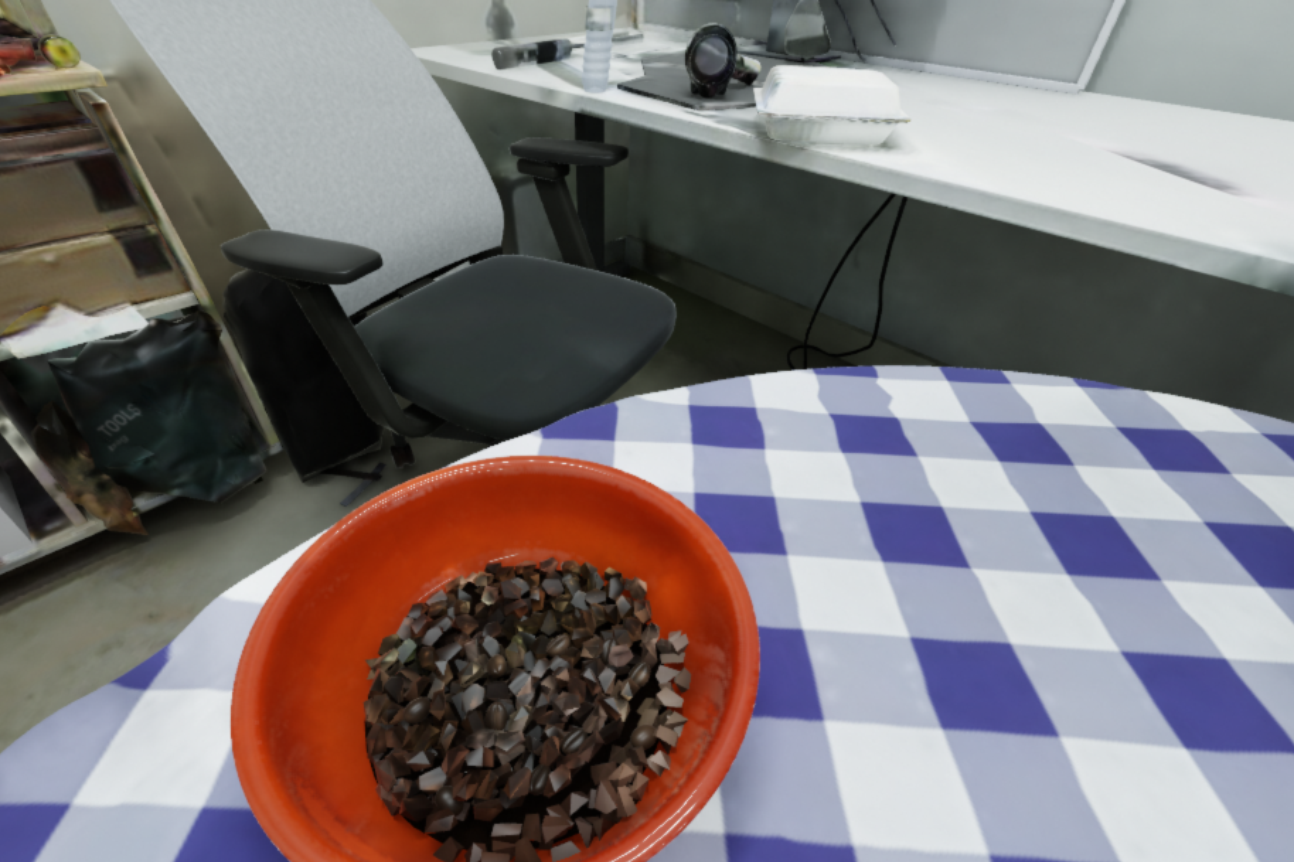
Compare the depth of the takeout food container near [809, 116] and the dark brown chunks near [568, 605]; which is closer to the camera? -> dark brown chunks
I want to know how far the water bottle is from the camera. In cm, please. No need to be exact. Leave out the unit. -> 107
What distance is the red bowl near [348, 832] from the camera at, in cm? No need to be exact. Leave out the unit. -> 17
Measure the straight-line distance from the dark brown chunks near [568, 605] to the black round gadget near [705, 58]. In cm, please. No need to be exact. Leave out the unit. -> 103
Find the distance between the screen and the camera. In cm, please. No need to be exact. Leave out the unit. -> 126
